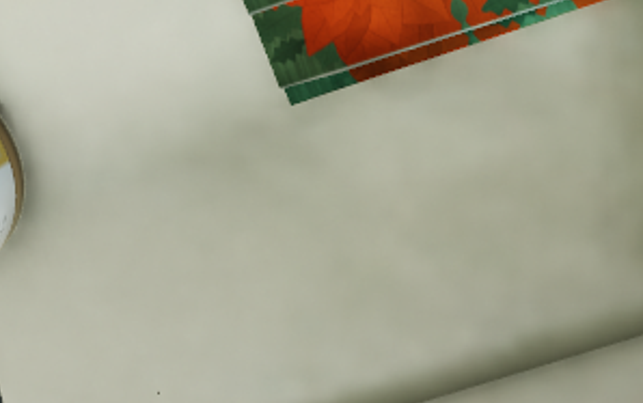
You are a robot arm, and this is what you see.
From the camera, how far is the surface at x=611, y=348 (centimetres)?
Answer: 30.0 cm.
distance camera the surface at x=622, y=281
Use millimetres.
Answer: 293 mm or so.
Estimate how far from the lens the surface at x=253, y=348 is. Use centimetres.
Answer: The camera is 31.9 cm from the surface at x=253, y=348.
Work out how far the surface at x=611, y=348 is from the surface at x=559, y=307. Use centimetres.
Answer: ~2.4 cm
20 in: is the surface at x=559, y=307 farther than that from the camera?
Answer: no
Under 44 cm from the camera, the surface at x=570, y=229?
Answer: yes
